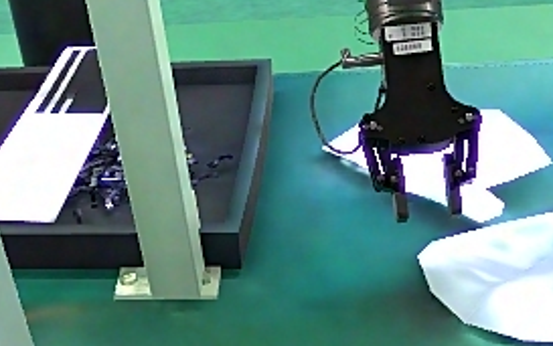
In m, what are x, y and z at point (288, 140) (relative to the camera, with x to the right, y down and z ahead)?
(0.011, -0.031, 0.944)

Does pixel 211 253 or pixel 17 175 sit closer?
pixel 211 253

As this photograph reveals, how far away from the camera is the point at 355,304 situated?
0.740 metres

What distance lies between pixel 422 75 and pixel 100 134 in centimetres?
34.6

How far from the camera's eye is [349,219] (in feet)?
2.729

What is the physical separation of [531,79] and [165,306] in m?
0.479

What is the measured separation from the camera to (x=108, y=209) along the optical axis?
82.3 centimetres

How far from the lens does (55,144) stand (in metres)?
0.886

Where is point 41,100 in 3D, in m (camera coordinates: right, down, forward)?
(-0.239, -0.074, 0.961)

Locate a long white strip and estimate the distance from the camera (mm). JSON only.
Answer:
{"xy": [63, 132], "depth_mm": 904}

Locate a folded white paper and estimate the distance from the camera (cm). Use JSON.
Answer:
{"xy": [487, 272], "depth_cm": 75.5}

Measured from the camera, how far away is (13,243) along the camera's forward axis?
2.566 ft

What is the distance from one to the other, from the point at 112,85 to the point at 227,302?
20.9 cm

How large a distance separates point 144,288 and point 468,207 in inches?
10.75

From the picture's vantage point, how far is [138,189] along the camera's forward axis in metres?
0.688

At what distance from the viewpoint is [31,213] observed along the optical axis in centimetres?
79.6

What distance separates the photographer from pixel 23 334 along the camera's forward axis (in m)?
0.398
